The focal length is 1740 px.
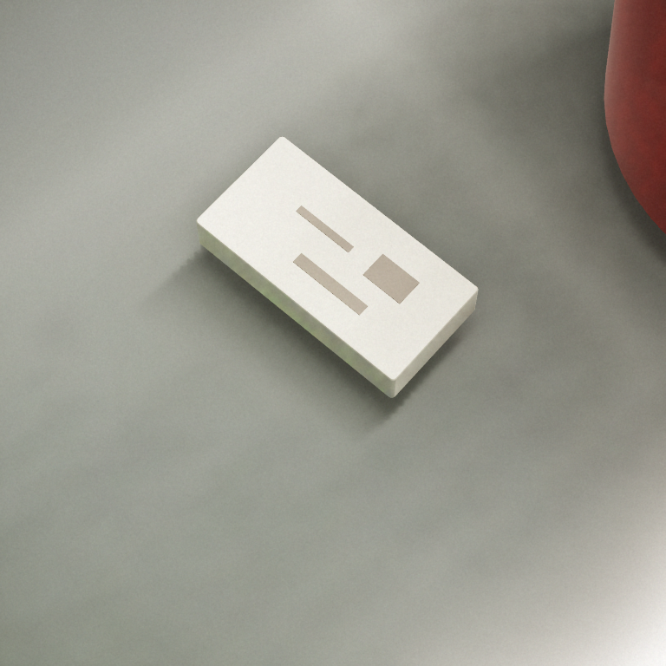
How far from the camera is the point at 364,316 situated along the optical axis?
0.389 metres

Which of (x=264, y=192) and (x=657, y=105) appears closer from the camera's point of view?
(x=657, y=105)

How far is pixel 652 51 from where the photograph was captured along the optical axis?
35.8 centimetres

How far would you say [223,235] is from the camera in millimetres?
397

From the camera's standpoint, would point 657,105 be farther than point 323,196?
No

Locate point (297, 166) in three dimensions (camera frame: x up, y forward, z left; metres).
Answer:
(0.039, 0.404, 0.008)

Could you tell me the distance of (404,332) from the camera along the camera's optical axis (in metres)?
0.388

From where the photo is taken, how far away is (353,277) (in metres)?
0.393

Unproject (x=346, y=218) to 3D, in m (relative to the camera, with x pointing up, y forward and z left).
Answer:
(0.026, 0.399, -0.003)

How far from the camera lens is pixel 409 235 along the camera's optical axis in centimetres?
39.7

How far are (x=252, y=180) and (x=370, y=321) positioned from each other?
1.75 inches

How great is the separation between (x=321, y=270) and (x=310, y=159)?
2.9 cm

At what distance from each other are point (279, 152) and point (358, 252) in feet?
0.104

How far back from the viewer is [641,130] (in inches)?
15.26

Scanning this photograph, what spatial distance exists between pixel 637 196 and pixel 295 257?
3.29 inches

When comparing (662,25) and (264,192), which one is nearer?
(662,25)

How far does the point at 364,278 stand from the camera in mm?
393

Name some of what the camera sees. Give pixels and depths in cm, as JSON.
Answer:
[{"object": "white eraser", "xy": [264, 219], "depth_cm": 39.9}]
